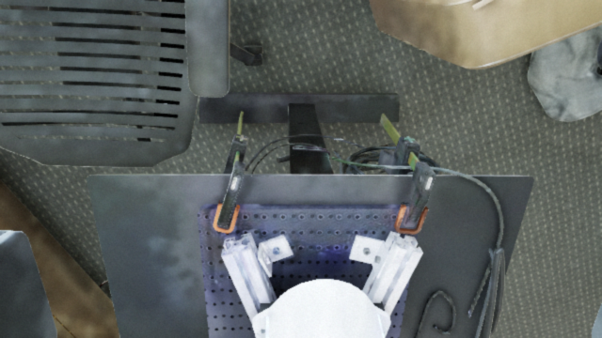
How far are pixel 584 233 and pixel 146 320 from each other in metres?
1.582

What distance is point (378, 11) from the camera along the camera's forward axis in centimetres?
95.4

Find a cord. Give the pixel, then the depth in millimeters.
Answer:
[433,296], 611 millimeters

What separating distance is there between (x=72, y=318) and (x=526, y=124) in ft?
5.185

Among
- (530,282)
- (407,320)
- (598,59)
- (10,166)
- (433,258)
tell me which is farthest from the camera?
(530,282)

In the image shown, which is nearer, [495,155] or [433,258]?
[433,258]

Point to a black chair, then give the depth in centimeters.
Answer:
(198,64), 48.0 centimeters

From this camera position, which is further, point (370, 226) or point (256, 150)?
point (256, 150)

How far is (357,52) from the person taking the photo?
1168 millimetres

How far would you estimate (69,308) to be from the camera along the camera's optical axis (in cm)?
121.9

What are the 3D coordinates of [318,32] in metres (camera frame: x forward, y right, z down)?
(1.139, 0.051, -0.399)

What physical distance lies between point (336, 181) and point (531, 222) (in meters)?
1.244

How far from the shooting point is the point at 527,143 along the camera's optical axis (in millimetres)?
1318

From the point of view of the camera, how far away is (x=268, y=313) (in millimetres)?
514

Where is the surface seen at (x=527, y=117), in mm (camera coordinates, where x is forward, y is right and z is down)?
(1280, 741, -168)

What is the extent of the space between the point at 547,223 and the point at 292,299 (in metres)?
1.341

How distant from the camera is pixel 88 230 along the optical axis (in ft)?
4.510

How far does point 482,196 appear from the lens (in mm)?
548

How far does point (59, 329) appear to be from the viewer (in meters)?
1.155
